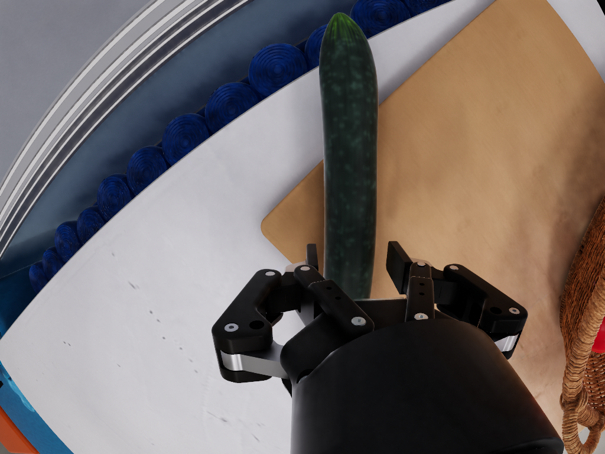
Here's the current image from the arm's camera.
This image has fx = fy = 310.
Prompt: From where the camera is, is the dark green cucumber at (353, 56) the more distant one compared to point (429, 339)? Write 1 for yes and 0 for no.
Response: 1

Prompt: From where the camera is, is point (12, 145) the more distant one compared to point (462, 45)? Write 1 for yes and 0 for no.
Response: 1

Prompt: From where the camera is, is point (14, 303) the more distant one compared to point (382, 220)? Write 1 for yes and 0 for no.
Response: 1

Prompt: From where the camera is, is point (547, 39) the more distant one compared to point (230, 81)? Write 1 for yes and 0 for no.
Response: 0

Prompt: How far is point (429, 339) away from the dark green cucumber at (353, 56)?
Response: 17.6 centimeters

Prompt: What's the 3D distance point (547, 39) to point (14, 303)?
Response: 105.8 centimeters

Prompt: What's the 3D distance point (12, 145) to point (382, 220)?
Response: 50.6 centimeters

